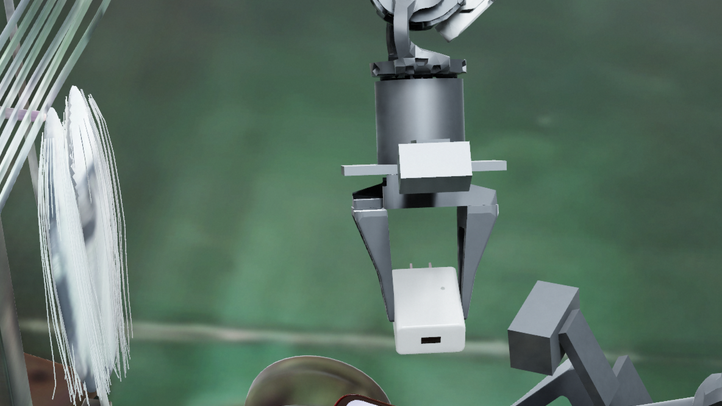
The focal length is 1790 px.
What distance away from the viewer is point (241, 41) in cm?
260.2

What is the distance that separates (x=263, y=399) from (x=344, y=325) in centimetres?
27.9

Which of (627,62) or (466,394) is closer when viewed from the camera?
(466,394)

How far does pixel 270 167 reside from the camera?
235.6 centimetres

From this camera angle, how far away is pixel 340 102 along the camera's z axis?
2.475 m

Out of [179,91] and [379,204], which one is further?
[179,91]

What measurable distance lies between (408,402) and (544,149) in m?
0.519

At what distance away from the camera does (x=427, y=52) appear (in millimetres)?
1111

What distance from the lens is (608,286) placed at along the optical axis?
2.156 meters

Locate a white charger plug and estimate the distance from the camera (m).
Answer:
(431,326), 1.129 m

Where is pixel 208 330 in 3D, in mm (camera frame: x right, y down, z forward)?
(-180, 150, 2101)

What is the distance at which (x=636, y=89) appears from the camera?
2.493 meters

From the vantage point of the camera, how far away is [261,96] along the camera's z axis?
248.9cm

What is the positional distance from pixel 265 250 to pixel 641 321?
47.0 centimetres

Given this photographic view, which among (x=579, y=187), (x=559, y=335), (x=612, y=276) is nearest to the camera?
(x=559, y=335)

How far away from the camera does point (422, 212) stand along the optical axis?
2.276 meters

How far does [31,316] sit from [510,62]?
0.814 metres

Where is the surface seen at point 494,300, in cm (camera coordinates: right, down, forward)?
(16.0, 11.7, 213.8)
